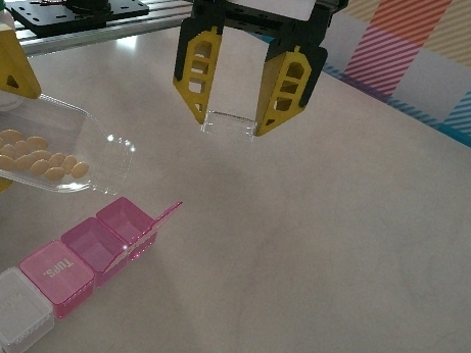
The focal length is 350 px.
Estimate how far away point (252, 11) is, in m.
0.223
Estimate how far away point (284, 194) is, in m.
0.337
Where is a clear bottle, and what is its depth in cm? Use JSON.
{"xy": [20, 128], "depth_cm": 17.5}
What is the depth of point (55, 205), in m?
0.274
